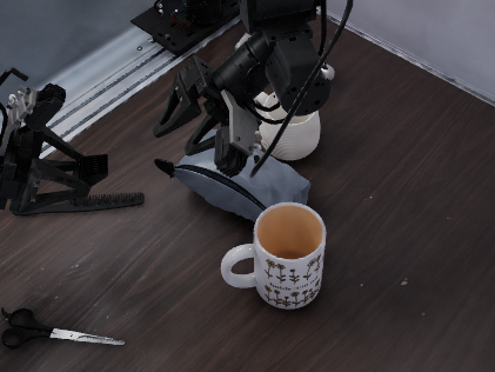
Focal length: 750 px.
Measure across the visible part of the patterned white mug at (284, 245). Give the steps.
Physical span ≈ 13.0 cm
Opposite edges: (261, 295), (304, 205)
Span in pixels = √((304 - 261)² + (295 - 205)²) = 100 px
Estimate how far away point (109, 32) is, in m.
1.323
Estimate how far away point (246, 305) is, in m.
0.952
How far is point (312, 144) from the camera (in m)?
1.096
